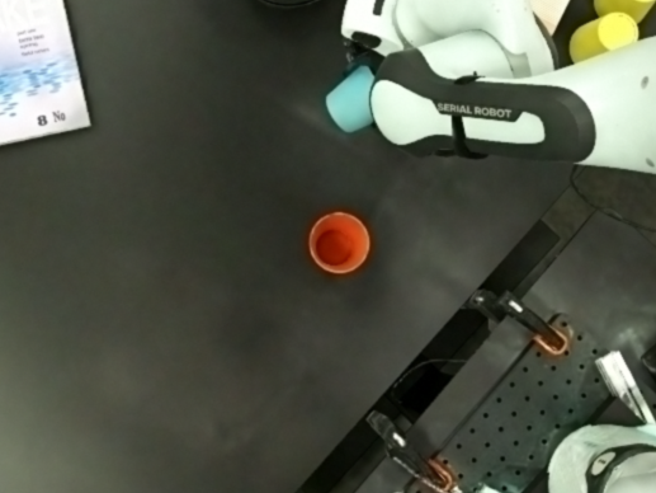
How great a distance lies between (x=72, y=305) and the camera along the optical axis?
51.15 inches

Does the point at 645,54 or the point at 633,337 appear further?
the point at 633,337

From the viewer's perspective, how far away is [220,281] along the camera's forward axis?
4.327ft

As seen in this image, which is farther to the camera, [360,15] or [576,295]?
[576,295]

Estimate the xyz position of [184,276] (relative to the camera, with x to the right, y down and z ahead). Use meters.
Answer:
(-0.196, 0.041, 1.315)

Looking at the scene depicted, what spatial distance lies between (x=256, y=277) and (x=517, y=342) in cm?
35.3

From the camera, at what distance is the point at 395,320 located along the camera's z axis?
133.5 cm

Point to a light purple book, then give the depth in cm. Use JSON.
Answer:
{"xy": [14, 29], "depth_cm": 130.7}

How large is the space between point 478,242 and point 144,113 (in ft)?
1.632

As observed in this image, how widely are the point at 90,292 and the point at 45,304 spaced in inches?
2.49

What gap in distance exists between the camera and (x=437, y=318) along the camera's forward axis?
1.340 m

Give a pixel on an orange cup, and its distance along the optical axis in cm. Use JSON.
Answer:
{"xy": [340, 247], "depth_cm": 133.2}

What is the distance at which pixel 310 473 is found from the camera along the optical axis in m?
1.309

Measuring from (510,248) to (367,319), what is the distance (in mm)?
223

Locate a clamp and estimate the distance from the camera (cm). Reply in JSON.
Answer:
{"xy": [386, 432], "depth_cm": 118.3}

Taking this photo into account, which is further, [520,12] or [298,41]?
[298,41]

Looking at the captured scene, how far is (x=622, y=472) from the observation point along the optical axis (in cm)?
102.7

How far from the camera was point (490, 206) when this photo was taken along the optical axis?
1359mm

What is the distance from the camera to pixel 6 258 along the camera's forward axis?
1.296 meters

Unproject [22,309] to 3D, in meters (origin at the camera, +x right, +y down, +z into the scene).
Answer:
(-0.414, 0.085, 1.293)
